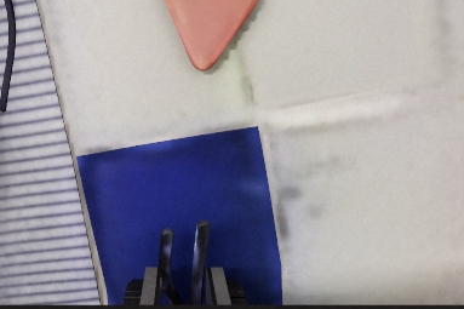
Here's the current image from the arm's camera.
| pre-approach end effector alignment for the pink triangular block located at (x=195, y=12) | 0.005 m right and 0.114 m up |
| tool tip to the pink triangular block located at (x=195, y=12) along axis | 0.021 m |
